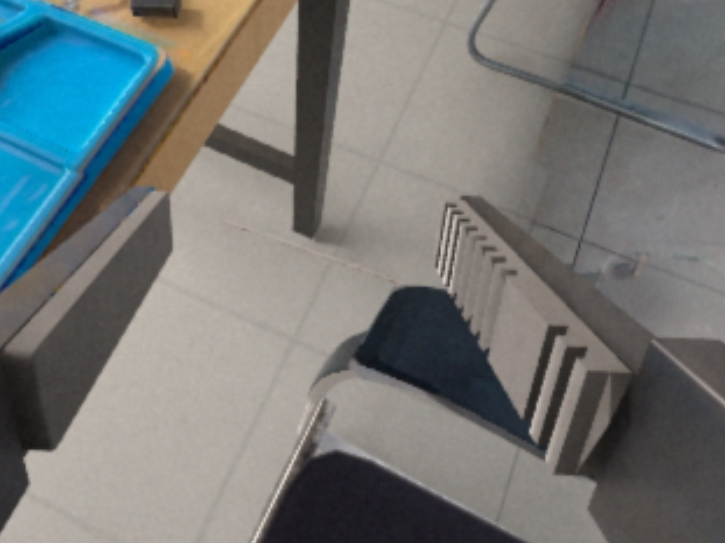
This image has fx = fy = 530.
(1) Tell me how far into the scene pixel <418, 143> sits, measured from the camera.
Solution: About 1088mm
(2) Let me know the depth of pixel <548, 157>.
Solution: About 1115mm
(3) Not the pixel distance, the real one: how far is pixel <618, 182> from pixel <227, 245>?
Solution: About 753mm
(4) Estimate the camera's range to pixel <29, 47>.
Solution: About 160mm
(5) what depth is pixel <551, 66> at
Solution: About 1209mm
